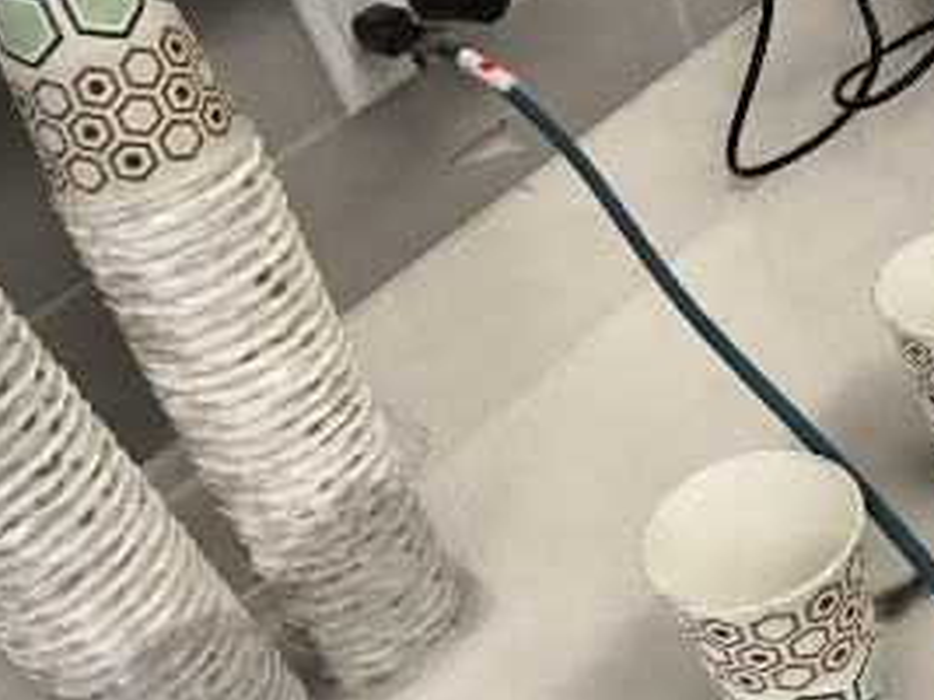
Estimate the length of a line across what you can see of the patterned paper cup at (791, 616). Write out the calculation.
Real size ≈ 7.3 cm
Opposite edges: (685, 631), (873, 605)
Size in the image = √((873 - 685)² + (631 - 605)²) = 190 px
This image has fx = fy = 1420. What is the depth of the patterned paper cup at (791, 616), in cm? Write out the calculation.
Depth = focal length × real size / size in the image = 1420 × 7.3 / 190 = 54.6 cm
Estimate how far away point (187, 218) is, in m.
0.583
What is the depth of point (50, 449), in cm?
56.9
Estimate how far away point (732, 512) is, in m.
0.588
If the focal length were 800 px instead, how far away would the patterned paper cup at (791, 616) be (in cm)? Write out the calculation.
Depth = focal length × real size / size in the image = 800 × 7.3 / 190 = 30.7 cm
